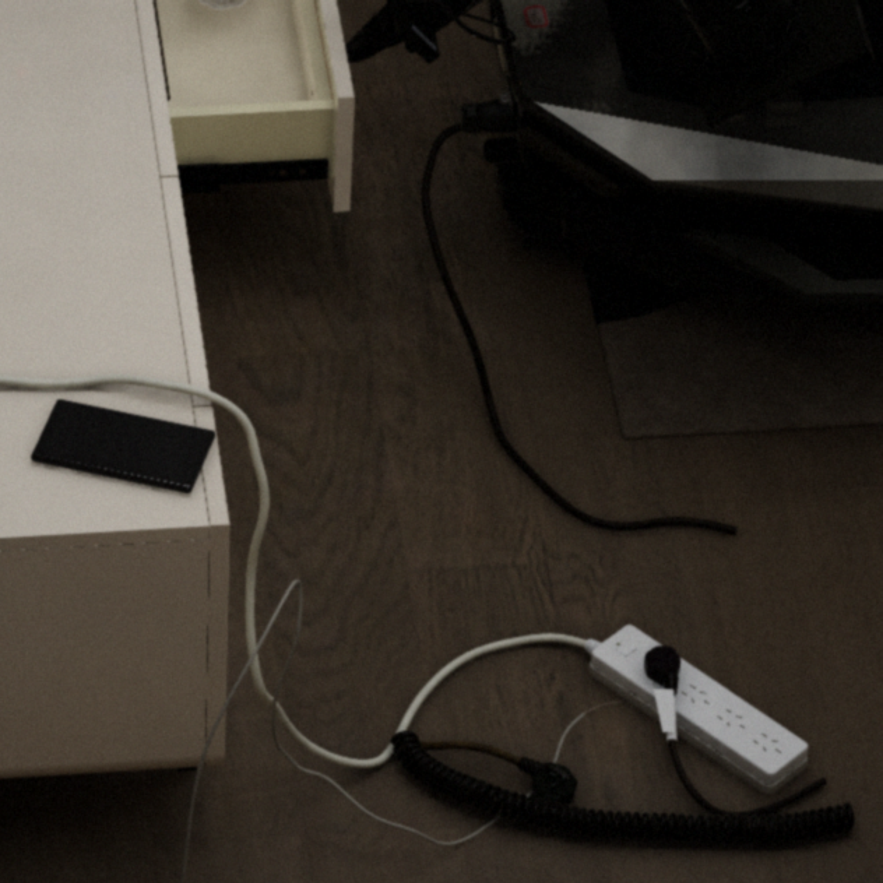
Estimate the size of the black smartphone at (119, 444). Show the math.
Real size ≈ 13.8 cm
Endpoints: (43, 429), (203, 462)
Apparent size = √((203 - 43)² + (462 - 429)²) = 163 px
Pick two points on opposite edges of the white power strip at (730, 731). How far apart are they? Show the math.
Real size ≈ 6.1 cm
Endpoints: (712, 758), (749, 704)
Apparent size = √((749 - 712)² + (758 - 704)²) = 65 px
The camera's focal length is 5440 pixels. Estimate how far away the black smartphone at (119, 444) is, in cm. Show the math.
Depth = focal length × real size / apparent size = 5440 × 13.8 / 163 = 460.6 cm
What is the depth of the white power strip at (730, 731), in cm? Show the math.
Depth = focal length × real size / apparent size = 5440 × 6.1 / 65 = 510.5 cm
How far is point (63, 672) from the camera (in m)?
4.527
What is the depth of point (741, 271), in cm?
517.4
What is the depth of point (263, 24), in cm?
531.4
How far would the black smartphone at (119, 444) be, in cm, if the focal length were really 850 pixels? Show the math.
Depth = focal length × real size / apparent size = 850 × 13.8 / 163 = 72.0 cm
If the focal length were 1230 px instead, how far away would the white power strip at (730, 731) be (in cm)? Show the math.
Depth = focal length × real size / apparent size = 1230 × 6.1 / 65 = 115.4 cm
